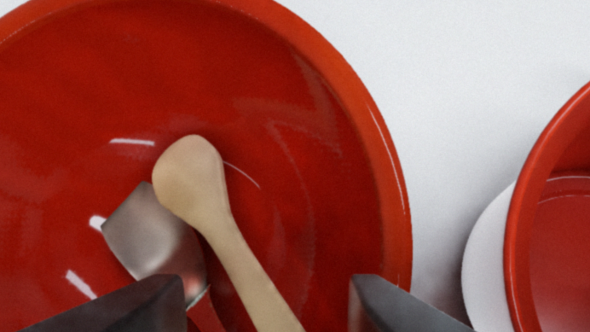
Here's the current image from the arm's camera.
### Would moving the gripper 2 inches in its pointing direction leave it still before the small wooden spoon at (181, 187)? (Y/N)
Y

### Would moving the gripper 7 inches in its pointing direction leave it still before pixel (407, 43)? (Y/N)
N

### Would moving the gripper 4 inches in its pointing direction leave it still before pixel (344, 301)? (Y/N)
N

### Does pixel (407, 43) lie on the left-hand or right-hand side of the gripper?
Looks like right.

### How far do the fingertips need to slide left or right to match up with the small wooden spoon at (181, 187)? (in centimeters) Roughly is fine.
Approximately 4 centimeters to the left.

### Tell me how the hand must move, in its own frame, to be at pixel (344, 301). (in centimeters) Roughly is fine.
It's 2 centimeters to the right, 3 centimeters down and 5 centimeters forward in the gripper's frame.

